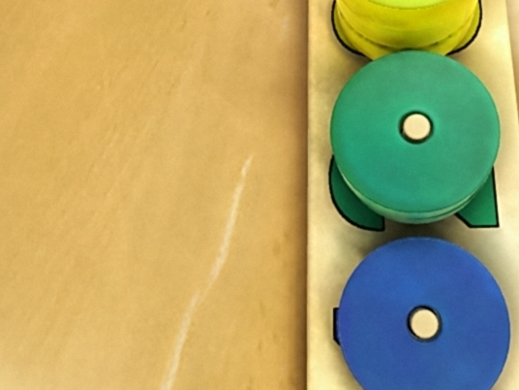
The camera is separated from the blue cylinder at pixel <396, 271> by 120mm.
Relative to the camera, the green disc at pixel <412, 75> sits at a depth of 121mm.
The breadth of the green disc at pixel <412, 75> is about 37mm.
